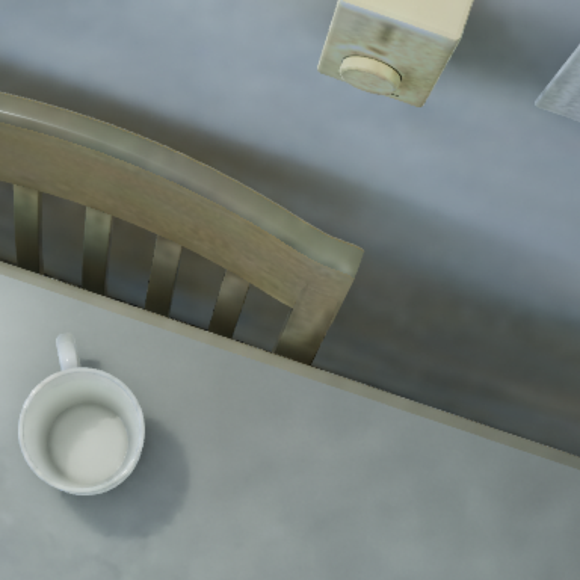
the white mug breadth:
0.1 metres
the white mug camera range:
1.3 metres
